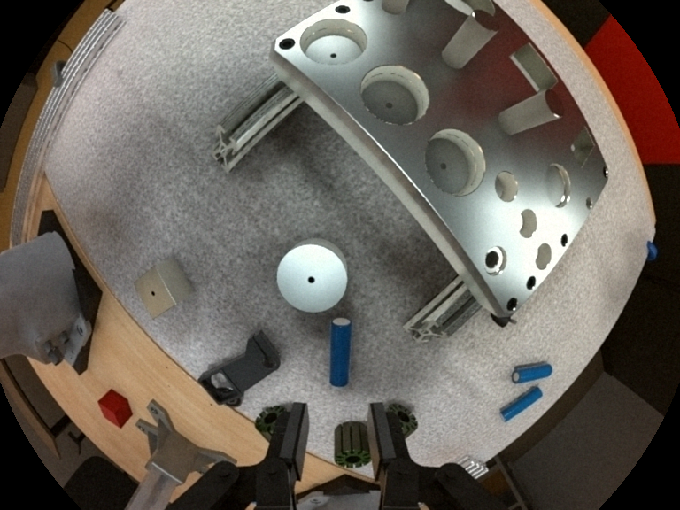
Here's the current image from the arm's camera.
the round grey metal block seen at (307, 267) depth from viewpoint:
16.7 centimetres
camera distance difference the stator seen at (352, 449) vs the square grey metal block seen at (152, 292):
2.8 centimetres
the dark grey bracket seen at (261, 347) vs the silver metal fixture board seen at (475, 73) closest:
The silver metal fixture board
3D dist the silver metal fixture board seen at (475, 73) to the stator seen at (352, 449):
32.9 centimetres
more remote of the point at (537, 171) and the point at (429, 319):
The point at (429, 319)
depth reading for the point at (518, 380):
21.0 centimetres
camera range to the point at (475, 268):
13.5 centimetres
straight-line distance the round grey metal block seen at (307, 267) to the point at (390, 69):
13.8 centimetres
